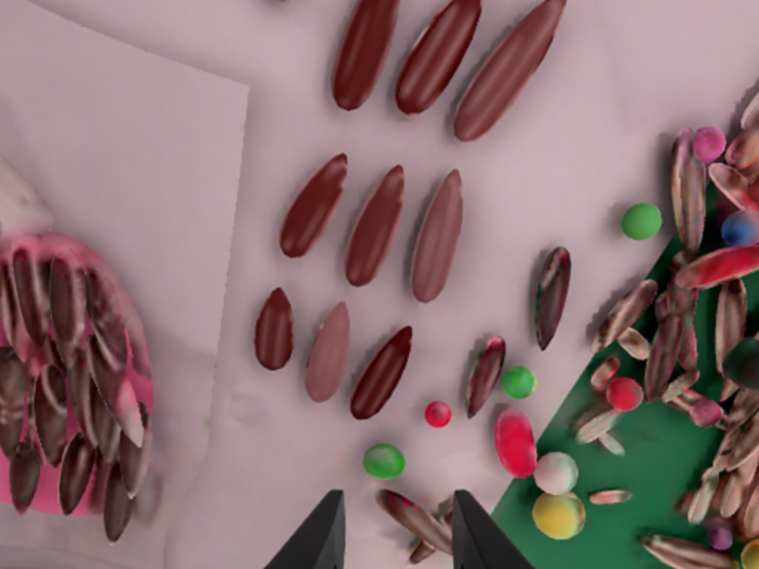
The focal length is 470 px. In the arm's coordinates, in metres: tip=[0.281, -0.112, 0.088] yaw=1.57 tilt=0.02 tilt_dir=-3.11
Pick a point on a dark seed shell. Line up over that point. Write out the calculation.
Dark seed shell: pixel (492, 360)
Where the gripper would land: (398, 462)
Offset right in the picture ≈ 0.022 m
Offset up in the picture ≈ 0.027 m
Picture right, in the arm's axes = (cos(yaw), sin(yaw)) = (cos(1.57), sin(1.57)) = (0.001, 1.000)
Picture up, in the arm's axes = (-sin(yaw), cos(yaw)) = (-1.000, 0.001)
Move = offset right × picture right + offset up × picture up = 0.022 × (0.001, 1.000) + 0.027 × (-1.000, 0.001) = (-0.027, 0.022) m
Target = tip + move = (0.281, -0.112) + (-0.027, 0.022) = (0.254, -0.090) m
Distance to move = √((-0.027)² + 0.022²) = 0.035 m
Lined up before moving (within 0.02 m)? 0.035 ≥ 0.02, so no
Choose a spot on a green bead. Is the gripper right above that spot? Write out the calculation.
Green bead: pixel (381, 460)
Where the gripper would land: (398, 462)
Offset right in the picture ≈ -0.005 m
Offset up in the picture ≈ 0.001 m
Picture right, in the arm's axes = (cos(yaw), sin(yaw)) = (cos(1.57), sin(1.57)) = (0.001, 1.000)
Picture up, in the arm's axes = (-sin(yaw), cos(yaw)) = (-1.000, 0.001)
Move = offset right × picture right + offset up × picture up = -0.005 × (0.001, 1.000) + 0.001 × (-1.000, 0.001) = (-0.001, -0.005) m
Target = tip + move = (0.281, -0.112) + (-0.001, -0.005) = (0.280, -0.117) m
Distance to move = √((-0.001)² + (-0.005)²) = 0.005 m
Lined up (within 0.02 m)? 0.005 < 0.02, so yes
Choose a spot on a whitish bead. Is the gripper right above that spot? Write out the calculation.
Whitish bead: pixel (559, 473)
Where the gripper would land: (398, 462)
Offset right in the picture ≈ 0.041 m
Offset up in the picture ≈ -0.003 m
Picture right, in the arm's axes = (cos(yaw), sin(yaw)) = (cos(1.57), sin(1.57)) = (0.001, 1.000)
Picture up, in the arm's axes = (-sin(yaw), cos(yaw)) = (-1.000, 0.001)
Move = offset right × picture right + offset up × picture up = 0.041 × (0.001, 1.000) + (-0.003) × (-1.000, 0.001) = (0.003, 0.041) m
Target = tip + move = (0.281, -0.112) + (0.003, 0.041) = (0.284, -0.071) m
Distance to move = √(0.003² + 0.041²) = 0.041 m
Lined up (within 0.02 m)? 0.041 ≥ 0.02, so no
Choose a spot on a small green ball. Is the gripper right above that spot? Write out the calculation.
Small green ball: pixel (645, 223)
Where the gripper would land: (398, 462)
Offset right in the picture ≈ 0.051 m
Offset up in the picture ≈ 0.061 m
Picture right, in the arm's axes = (cos(yaw), sin(yaw)) = (cos(1.57), sin(1.57)) = (0.001, 1.000)
Picture up, in the arm's axes = (-sin(yaw), cos(yaw)) = (-1.000, 0.001)
Move = offset right × picture right + offset up × picture up = 0.051 × (0.001, 1.000) + 0.061 × (-1.000, 0.001) = (-0.061, 0.051) m
Target = tip + move = (0.281, -0.112) + (-0.061, 0.051) = (0.220, -0.061) m
Distance to move = √((-0.061)² + 0.051²) = 0.080 m
Lined up (within 0.02 m)? 0.080 ≥ 0.02, so no
